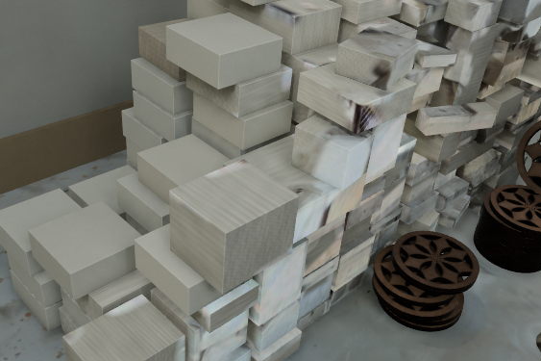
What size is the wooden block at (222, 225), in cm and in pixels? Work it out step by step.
Physical size ≈ 14.2 cm
Endpoints: (175, 254), (287, 187)
Size in the image = √((287 - 175)² + (254 - 187)²) = 131 px
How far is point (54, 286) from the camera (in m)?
0.789
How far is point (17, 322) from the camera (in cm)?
82.7
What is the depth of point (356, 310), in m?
0.920
